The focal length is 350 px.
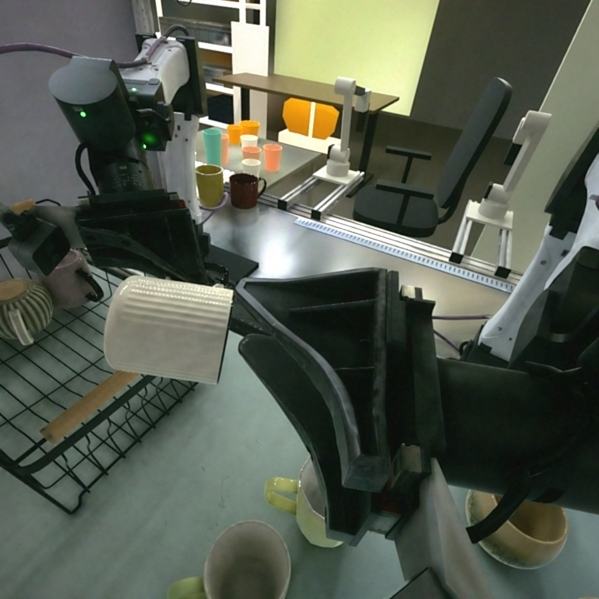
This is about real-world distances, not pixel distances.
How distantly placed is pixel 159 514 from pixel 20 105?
75.2 cm

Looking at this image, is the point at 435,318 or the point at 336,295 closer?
the point at 336,295

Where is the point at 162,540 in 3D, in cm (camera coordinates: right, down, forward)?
(-16.7, 29.5, 43.2)

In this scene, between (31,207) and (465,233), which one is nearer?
(31,207)

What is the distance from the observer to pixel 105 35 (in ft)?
2.470

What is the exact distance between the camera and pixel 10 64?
2.052 ft

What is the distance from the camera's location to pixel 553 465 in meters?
0.134

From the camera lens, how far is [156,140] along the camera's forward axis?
41.8 centimetres

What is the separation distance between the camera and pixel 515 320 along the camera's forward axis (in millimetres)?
457

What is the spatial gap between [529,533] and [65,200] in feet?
3.404

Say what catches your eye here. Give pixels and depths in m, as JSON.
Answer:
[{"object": "dark red mug", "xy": [240, 199], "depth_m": 1.090}, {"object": "white ribbed mug", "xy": [145, 313], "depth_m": 0.284}, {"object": "black wire dish rack", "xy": [123, 378], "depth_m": 0.371}]

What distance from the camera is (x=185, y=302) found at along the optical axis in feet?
0.973

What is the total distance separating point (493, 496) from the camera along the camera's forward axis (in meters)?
0.419

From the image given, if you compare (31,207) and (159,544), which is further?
(159,544)

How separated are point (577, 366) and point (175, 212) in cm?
33.1

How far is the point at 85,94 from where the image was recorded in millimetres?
310

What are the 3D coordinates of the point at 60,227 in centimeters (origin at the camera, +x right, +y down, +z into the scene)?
(-22.9, -6.9, 33.9)

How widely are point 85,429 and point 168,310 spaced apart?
0.195 meters
